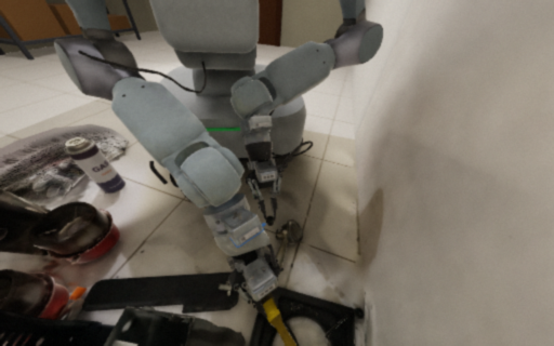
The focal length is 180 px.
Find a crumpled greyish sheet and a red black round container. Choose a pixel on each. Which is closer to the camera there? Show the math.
Crumpled greyish sheet: at (48, 197), depth ≈ 56.1 cm
Red black round container: at (95, 236), depth ≈ 43.6 cm
Compare the depths: 43.6 < 56.1
Answer: red black round container
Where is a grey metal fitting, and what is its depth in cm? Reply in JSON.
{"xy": [288, 231], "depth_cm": 49.9}
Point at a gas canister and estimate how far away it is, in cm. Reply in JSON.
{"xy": [103, 175], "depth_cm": 56.8}
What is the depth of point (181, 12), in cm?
34.0
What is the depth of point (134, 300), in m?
0.407
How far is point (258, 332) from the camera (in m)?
0.377
